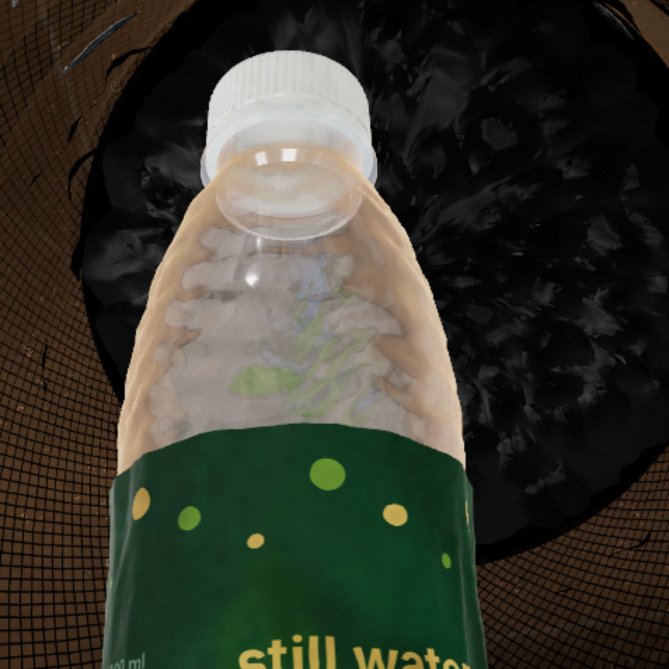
- Depth estimate for the clear plastic bottle at (246, 606), please. [mm] Format: JSON
- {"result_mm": 128}
- How far does pixel (560, 107) lie from the point of view of this shot (mm)? Format: JSON
- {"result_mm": 285}
- i need the depth for pixel (448, 185)
[mm] Format: JSON
- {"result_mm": 302}
